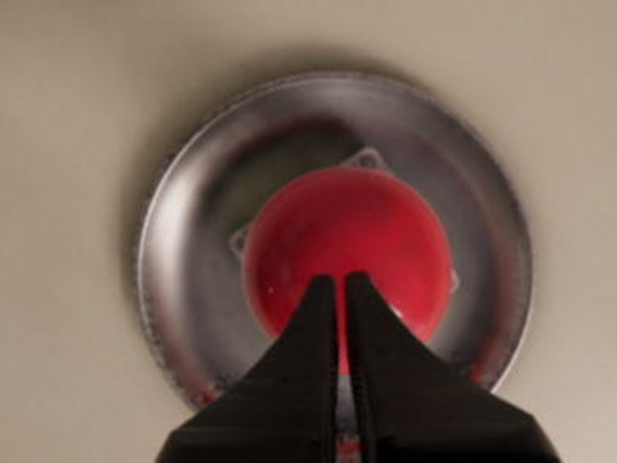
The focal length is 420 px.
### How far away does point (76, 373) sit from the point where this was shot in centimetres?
24.3

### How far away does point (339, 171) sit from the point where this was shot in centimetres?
17.0

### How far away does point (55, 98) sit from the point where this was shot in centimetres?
22.7

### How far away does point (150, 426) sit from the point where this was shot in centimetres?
24.5

